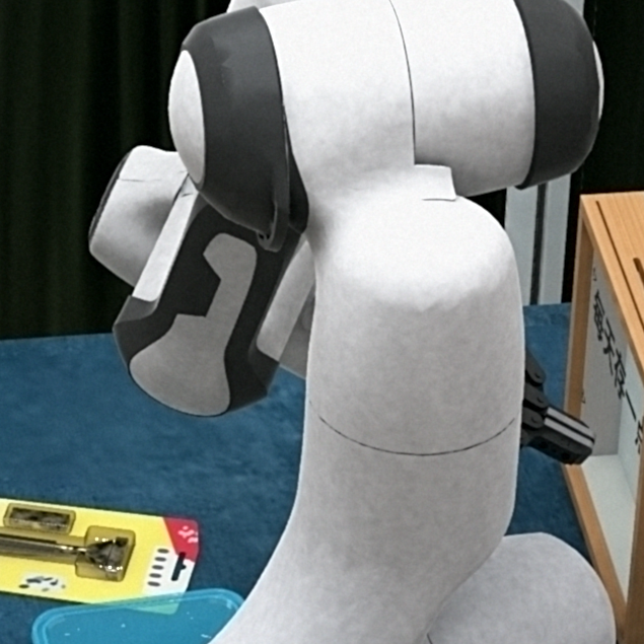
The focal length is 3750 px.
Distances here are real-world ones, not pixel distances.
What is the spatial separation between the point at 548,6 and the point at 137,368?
1.486ft

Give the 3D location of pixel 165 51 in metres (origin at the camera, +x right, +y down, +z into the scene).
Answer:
(-0.116, -0.201, 2.789)

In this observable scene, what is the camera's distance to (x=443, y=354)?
1826mm

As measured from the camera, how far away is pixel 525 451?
107.52 inches

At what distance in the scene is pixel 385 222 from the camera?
183.2 cm

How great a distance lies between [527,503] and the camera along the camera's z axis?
2.682 meters

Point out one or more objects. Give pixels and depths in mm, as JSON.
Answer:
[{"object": "yellow razor package", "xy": [85, 554], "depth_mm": 2599}, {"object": "wooden coin box", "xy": [635, 546], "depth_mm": 2482}]

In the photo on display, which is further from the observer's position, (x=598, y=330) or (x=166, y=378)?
(x=598, y=330)

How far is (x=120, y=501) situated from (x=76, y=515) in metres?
0.036

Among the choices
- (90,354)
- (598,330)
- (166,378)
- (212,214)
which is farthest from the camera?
(90,354)

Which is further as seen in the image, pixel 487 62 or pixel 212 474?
pixel 212 474

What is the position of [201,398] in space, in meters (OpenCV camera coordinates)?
(-0.071, 0.045, 2.217)

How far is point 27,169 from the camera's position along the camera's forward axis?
286.1 centimetres

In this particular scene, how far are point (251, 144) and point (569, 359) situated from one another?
2.836ft

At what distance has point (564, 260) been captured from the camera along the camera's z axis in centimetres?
292.3

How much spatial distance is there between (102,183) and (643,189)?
42.5 centimetres

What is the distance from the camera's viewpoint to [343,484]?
188.2cm

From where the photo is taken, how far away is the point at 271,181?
183.6 centimetres
